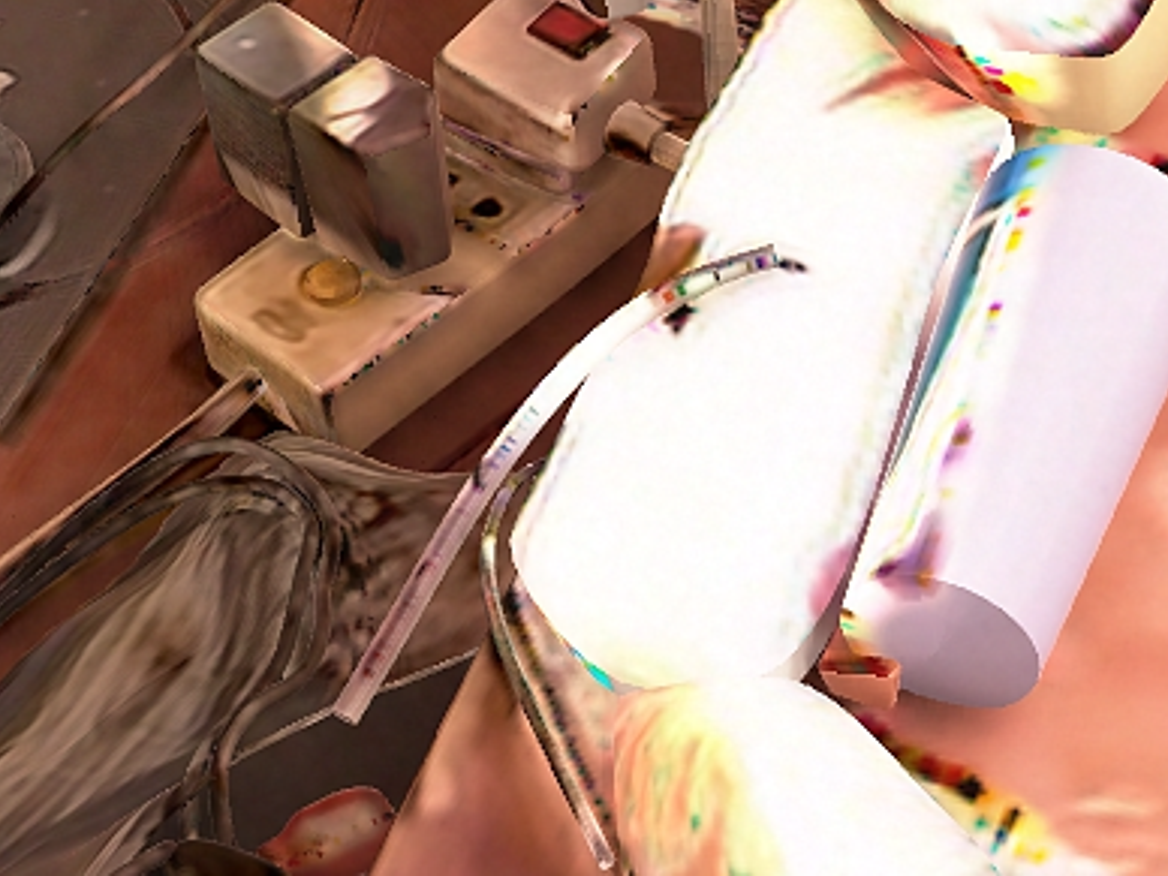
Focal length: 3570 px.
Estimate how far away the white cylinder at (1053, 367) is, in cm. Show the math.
True span ≈ 9.3 cm
Endpoints: (943, 701), (1125, 153)
Apparent span = √((1125 - 943)² + (701 - 153)²) = 577 px
Depth = focal length · true span / apparent span = 3570 · 9.3 / 577 = 57.5 cm
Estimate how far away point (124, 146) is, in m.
0.96
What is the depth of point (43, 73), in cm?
98.1
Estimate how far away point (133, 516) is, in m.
0.82
